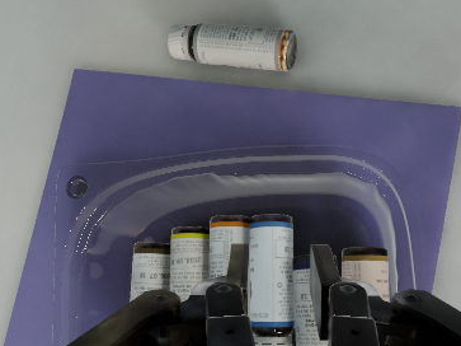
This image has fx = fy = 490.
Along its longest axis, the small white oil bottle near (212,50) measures 6.6 cm.
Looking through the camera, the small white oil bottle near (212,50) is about 29.3 cm away.
